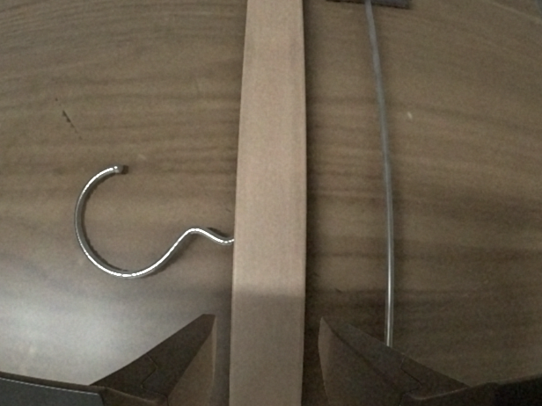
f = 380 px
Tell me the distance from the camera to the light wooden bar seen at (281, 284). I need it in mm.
138 millimetres

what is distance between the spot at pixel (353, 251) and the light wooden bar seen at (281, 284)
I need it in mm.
39 millimetres

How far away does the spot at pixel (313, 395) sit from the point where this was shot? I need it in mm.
142 millimetres

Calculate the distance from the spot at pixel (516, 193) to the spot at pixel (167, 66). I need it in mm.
191 millimetres

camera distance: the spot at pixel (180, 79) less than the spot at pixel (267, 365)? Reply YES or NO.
NO

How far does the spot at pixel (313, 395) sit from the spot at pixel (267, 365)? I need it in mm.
30 millimetres

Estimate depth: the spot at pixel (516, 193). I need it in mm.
173 millimetres

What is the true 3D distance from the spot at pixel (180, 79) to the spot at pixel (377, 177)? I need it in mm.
104 millimetres

